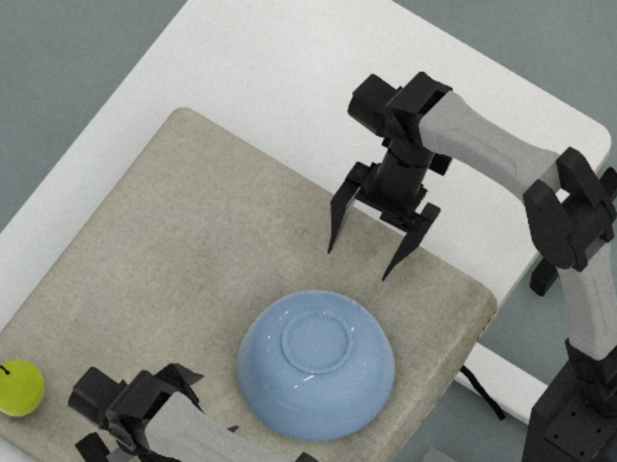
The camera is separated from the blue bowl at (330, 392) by 4.5 m.
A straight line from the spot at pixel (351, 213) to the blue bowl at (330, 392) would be 0.3 m long.
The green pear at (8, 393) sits 4.5 m from the camera.
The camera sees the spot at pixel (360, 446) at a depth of 4.5 m.
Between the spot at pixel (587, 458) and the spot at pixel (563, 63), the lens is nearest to the spot at pixel (587, 458).
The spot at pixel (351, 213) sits 4.7 m from the camera.
